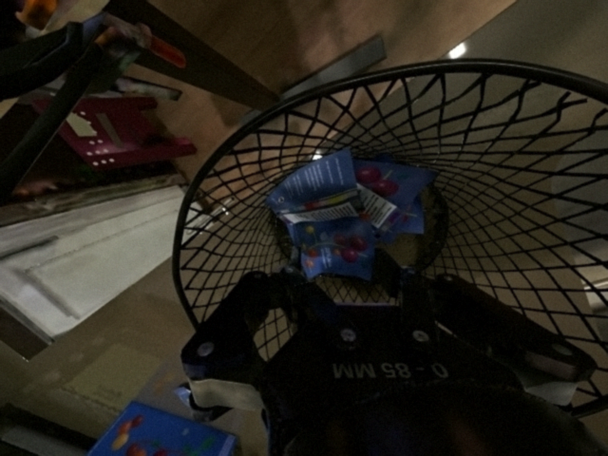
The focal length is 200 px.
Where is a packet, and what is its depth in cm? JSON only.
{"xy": [388, 213], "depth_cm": 14.2}
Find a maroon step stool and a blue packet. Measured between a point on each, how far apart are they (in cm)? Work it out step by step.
Maroon step stool: at (105, 140), depth ≈ 82.9 cm
Blue packet: at (292, 202), depth ≈ 14.4 cm
Offset across the image ≈ 89.3 cm
Depth offset = 82.9 - 14.4 = 68.5 cm
Total distance = √(offset across the image² + depth offset²) = √(89.3² + 68.5²) = 112.5 cm
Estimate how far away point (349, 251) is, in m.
0.171
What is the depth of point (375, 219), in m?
0.149
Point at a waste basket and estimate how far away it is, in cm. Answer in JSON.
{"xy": [388, 73], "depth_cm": 5.8}
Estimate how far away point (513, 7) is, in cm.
11.6
